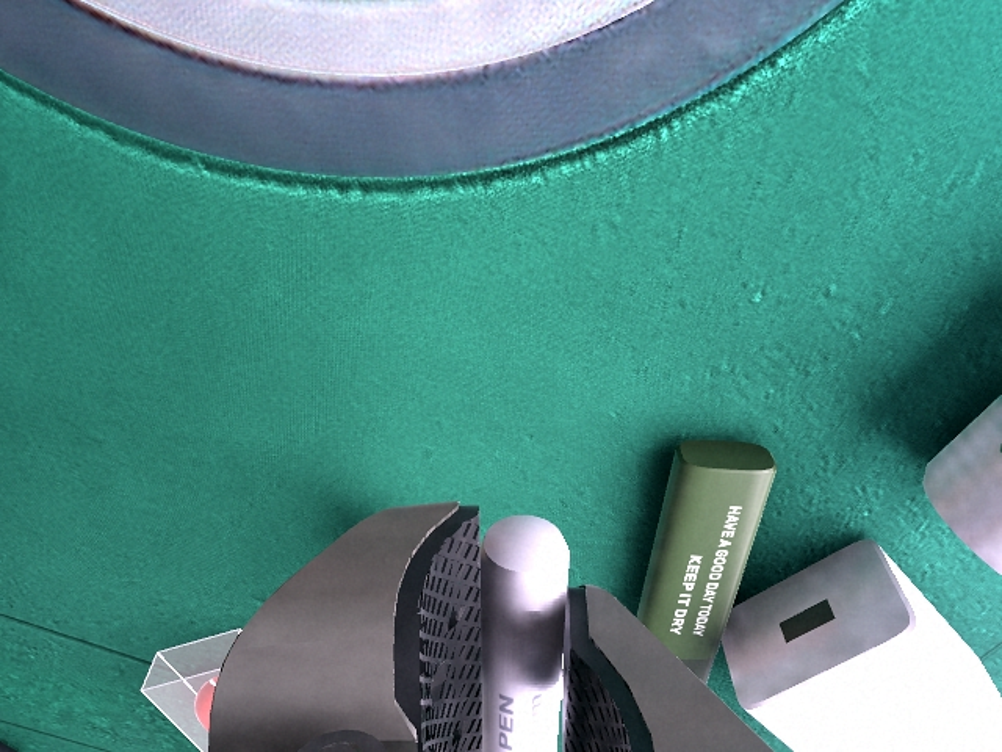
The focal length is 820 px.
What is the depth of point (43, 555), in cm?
21.5
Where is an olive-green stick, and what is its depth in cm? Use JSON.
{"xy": [695, 522], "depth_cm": 19.3}
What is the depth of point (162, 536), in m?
0.211
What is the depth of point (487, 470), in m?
0.199
